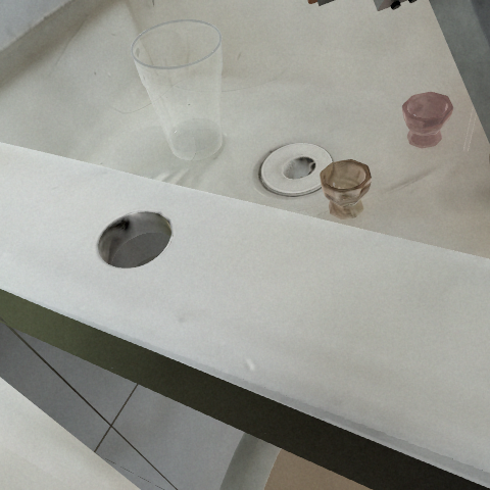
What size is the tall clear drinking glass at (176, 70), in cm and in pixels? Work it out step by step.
True size ≈ 11.0 cm
Edge pixels: (176, 19), (176, 156)
Size in the image = 156 - 19 = 137 px
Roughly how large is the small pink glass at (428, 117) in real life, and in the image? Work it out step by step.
True size ≈ 4.1 cm
Edge pixels: (424, 92), (434, 144)
Size in the image = √((434 - 424)² + (144 - 92)²) = 53 px
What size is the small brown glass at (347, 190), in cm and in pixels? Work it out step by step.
True size ≈ 4.1 cm
Edge pixels: (342, 160), (352, 216)
Size in the image = √((352 - 342)² + (216 - 160)²) = 57 px
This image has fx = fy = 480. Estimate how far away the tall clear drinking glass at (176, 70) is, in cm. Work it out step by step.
Depth = focal length · true size / size in the image = 480 · 11.0 / 137 = 38.5 cm
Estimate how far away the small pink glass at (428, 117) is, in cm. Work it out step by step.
Depth = focal length · true size / size in the image = 480 · 4.1 / 53 = 37.1 cm
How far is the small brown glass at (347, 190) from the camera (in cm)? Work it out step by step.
Depth = focal length · true size / size in the image = 480 · 4.1 / 57 = 34.5 cm
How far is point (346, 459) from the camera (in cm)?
17.8
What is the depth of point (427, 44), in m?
0.400
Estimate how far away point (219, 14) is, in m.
0.478
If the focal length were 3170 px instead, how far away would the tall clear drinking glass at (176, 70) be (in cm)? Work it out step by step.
Depth = focal length · true size / size in the image = 3170 · 11.0 / 137 = 254.5 cm
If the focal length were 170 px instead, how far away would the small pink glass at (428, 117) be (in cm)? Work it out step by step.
Depth = focal length · true size / size in the image = 170 · 4.1 / 53 = 13.2 cm
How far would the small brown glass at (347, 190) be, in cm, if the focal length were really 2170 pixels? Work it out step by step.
Depth = focal length · true size / size in the image = 2170 · 4.1 / 57 = 156.1 cm
